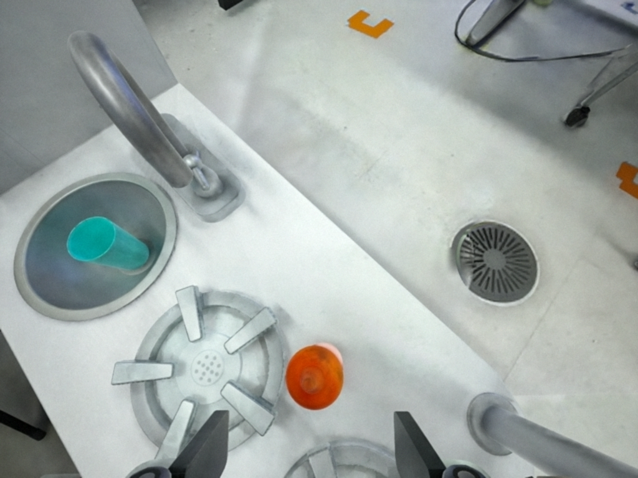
lateral correction for the faucet handle located at x=207, y=177 - Left: 105 millimeters
jaw tip to the turquoise cup distance - 274 millimeters
the point at x=66, y=267 fingertip range - 346 millimeters
the point at x=47, y=122 lateral offset relative to the gripper - Left: 290 millimeters
tool-frame planar fingertip move to the point at x=160, y=439 - Left: 124 millimeters, then down: 61 millimeters
axial distance tip to the faucet handle located at x=207, y=177 - 114 millimeters
in-hand camera vertical offset from the gripper's centerline to the faucet handle located at x=207, y=177 - Up: 162 millimeters
the point at x=47, y=122 along-axis distance ahead of gripper - 137 millimeters
